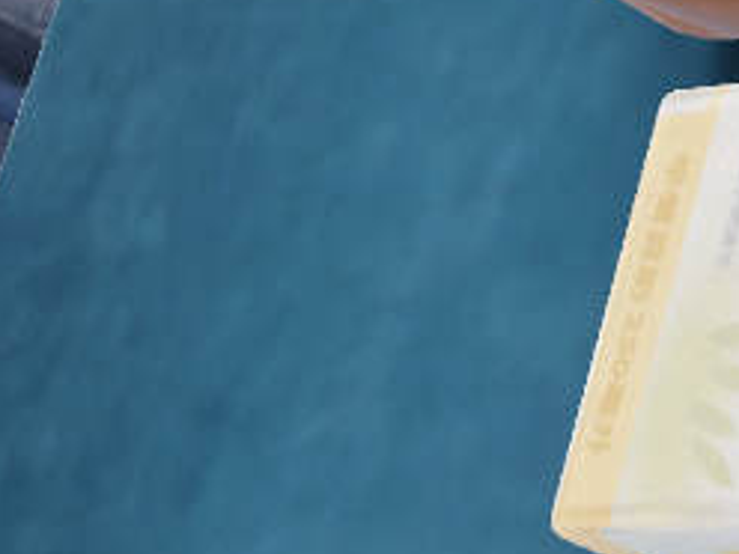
Operator: From where the camera is, is the spot at <93, 135> the more distant one compared to the spot at <460, 293>?
Robot: Yes
Operator: Which one is closer up, the spot at <540, 1> or the spot at <728, 552>?
Robot: The spot at <728, 552> is closer to the camera.
Operator: Depth estimate for the spot at <287, 7>, please. Answer in millimeters.
Robot: 681 millimetres, roughly.
Operator: Assess if the spot at <114, 394> is at a larger distance from the camera than the spot at <591, 397>.
Robot: Yes
Operator: distance from the spot at <540, 1> to the spot at <460, 293>? Answer in millimeters.
Robot: Roughly 59 millimetres.
